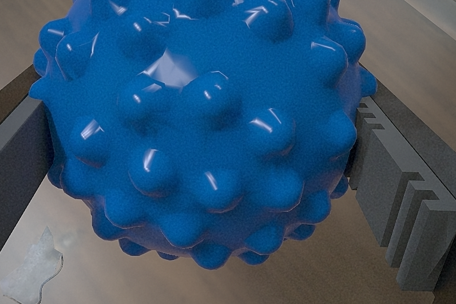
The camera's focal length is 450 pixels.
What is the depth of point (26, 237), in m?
0.172
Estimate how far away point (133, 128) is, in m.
0.059
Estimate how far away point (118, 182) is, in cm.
6.5
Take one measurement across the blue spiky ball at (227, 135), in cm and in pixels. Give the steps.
Physical size ≈ 4.6 cm
Endpoints: (50, 135), (357, 135)
Size in pixels = 357 - 50 = 307 px
